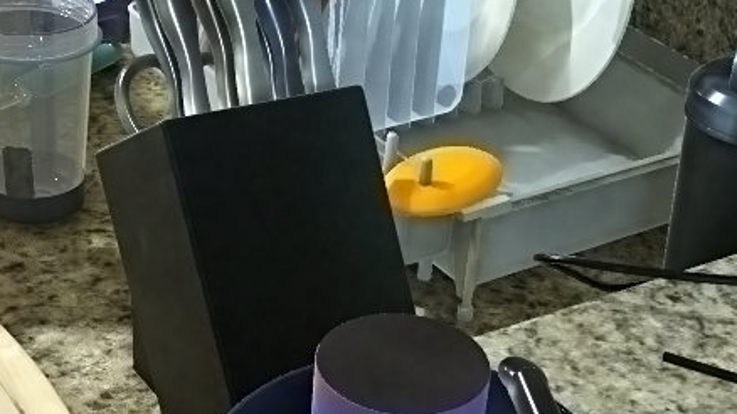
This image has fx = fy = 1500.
Depth order question: does the spot at <138, 164> come after the spot at <599, 209> going away from the camera? (yes/no)
No.
From the camera, how far is the spot at <265, 355>?
Roughly 0.840 m.
depth check: the spot at <153, 228> beyond the spot at <640, 68>? (yes/no)
No.
What is the direct line distance between the spot at <153, 228> and the spot at <298, 135>?
Roughly 0.096 m.
